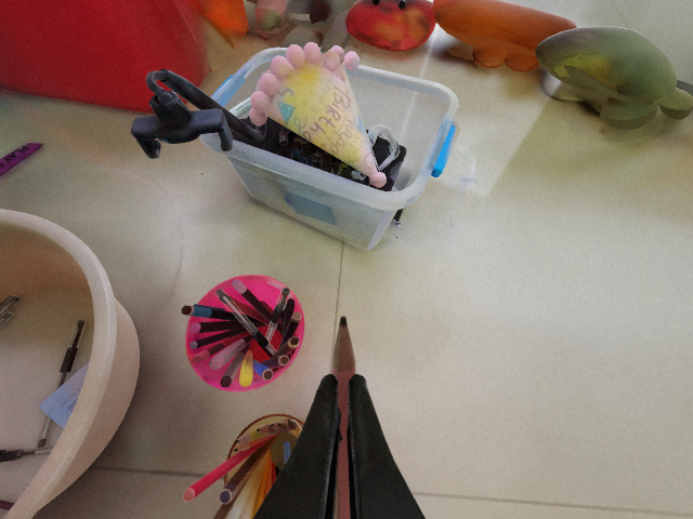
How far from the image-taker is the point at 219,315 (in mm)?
303

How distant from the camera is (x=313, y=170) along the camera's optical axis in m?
0.32

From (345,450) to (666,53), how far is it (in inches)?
52.62

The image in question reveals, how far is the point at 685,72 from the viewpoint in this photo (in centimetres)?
77.2

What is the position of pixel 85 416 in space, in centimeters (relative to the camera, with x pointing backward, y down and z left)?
(-23.3, 13.1, 21.8)

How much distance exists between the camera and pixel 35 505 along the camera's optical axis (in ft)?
0.69

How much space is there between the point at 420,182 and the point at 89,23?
0.53 m

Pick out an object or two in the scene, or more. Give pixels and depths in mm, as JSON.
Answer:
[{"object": "yellow party hat", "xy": [311, 93], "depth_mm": 342}, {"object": "beige basin", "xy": [70, 279], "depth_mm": 395}, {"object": "black phone holder", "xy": [213, 116], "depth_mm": 246}]

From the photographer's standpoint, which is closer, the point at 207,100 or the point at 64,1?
the point at 207,100

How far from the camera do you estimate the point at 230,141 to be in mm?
261

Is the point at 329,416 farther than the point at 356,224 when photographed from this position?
No

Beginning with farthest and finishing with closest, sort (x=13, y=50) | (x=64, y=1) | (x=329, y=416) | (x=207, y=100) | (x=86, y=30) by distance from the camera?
(x=13, y=50) → (x=86, y=30) → (x=64, y=1) → (x=207, y=100) → (x=329, y=416)

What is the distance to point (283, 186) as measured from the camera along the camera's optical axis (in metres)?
0.40

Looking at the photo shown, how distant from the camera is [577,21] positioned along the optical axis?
33.33 inches

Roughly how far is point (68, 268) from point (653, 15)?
164.8 centimetres

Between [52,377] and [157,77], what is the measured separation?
0.40 metres

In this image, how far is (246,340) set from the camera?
0.37 meters

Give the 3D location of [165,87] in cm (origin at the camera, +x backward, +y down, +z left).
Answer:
(-51.3, -31.7, 33.3)
